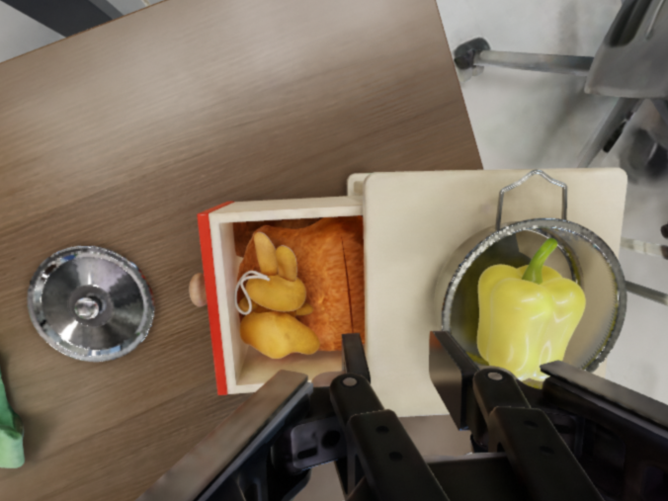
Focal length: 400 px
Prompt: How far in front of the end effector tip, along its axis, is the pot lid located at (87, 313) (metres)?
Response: about 0.155 m

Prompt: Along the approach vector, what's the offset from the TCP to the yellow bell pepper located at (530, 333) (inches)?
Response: about 1.0 in

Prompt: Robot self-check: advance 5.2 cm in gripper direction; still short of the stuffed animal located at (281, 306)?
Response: yes

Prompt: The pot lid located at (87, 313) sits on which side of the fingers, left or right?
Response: left

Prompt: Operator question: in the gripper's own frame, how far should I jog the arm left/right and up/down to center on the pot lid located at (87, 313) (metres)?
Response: 0.212 m to the left, then 0.037 m down

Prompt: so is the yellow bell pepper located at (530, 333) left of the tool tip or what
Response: no

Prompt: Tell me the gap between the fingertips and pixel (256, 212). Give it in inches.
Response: about 4.5 in

